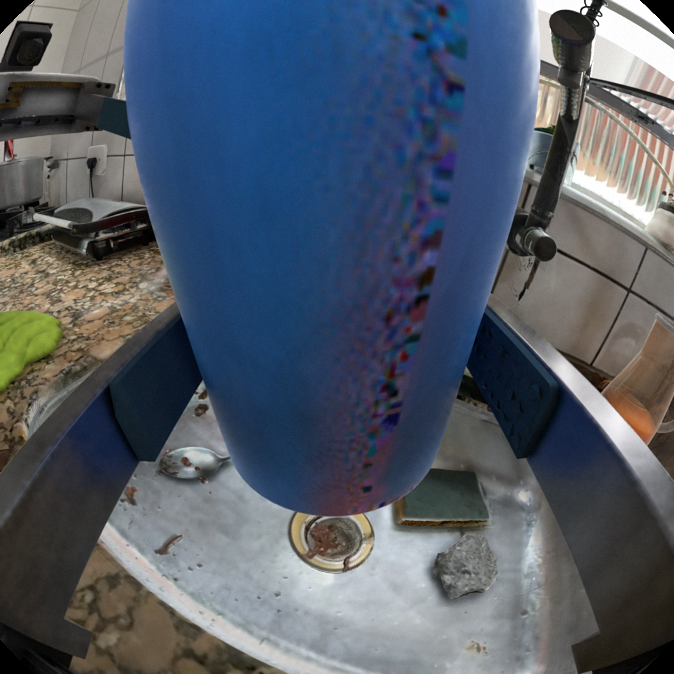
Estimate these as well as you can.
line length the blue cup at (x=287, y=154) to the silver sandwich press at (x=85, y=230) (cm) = 52.3
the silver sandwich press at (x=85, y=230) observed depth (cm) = 35.2
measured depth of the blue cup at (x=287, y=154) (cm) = 2.7
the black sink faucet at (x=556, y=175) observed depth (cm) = 22.3
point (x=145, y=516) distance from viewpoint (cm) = 23.8
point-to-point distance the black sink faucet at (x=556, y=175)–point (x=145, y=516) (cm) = 53.2
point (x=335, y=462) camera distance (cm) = 5.5
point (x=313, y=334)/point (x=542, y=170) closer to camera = point (x=313, y=334)
